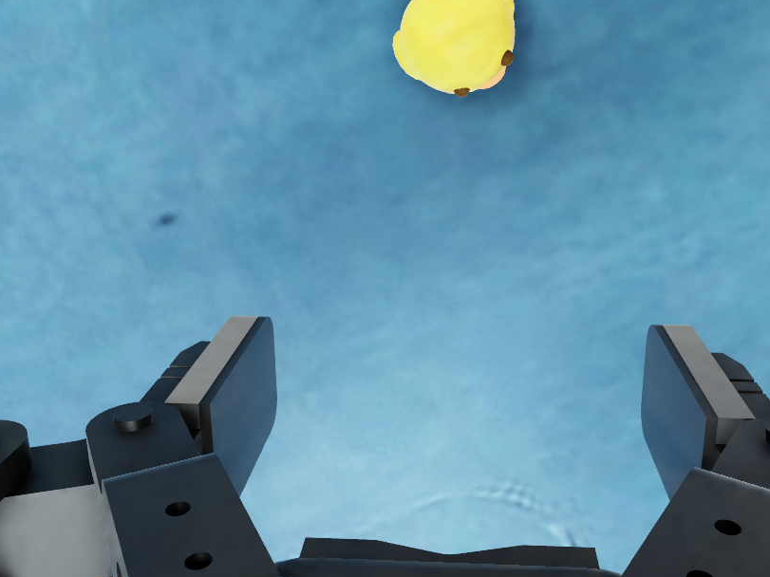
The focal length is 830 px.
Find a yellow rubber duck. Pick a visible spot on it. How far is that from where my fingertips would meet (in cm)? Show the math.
Where the fingertips would meet: pixel (457, 367), depth ≈ 15.4 cm
Yellow rubber duck: pixel (438, 23), depth ≈ 22.1 cm
Ahead = object depth - fingertip depth = 22.1 - 15.4 = 6.7 cm
Right of the fingertips ≈ -0.2 cm
Down from the fingertips ≈ -8.1 cm
Straight-line distance = sqrt(ahead^2 + right^2 + down^2) = sqrt(6.7^2 + (-0.2)^2 + (-8.1)^2) = 10.5 cm
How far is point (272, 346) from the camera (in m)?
0.153
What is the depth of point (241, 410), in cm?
13.4
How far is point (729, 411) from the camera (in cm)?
11.5
